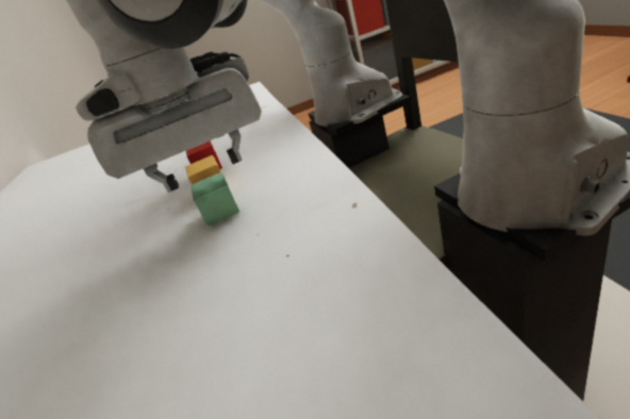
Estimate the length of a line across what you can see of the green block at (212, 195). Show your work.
Real size: about 6.4 cm
Opposite edges: (204, 178), (223, 218)
Apparent size = sqrt((223 - 204)^2 + (218 - 178)^2) = 44 px
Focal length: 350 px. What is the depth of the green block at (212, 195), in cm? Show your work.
Depth = focal length * real size / apparent size = 350 * 6.4 / 44 = 50.9 cm
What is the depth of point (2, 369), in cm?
35.7
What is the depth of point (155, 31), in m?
0.274
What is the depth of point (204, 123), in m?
0.435
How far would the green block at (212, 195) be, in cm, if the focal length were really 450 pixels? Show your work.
Depth = focal length * real size / apparent size = 450 * 6.4 / 44 = 65.5 cm
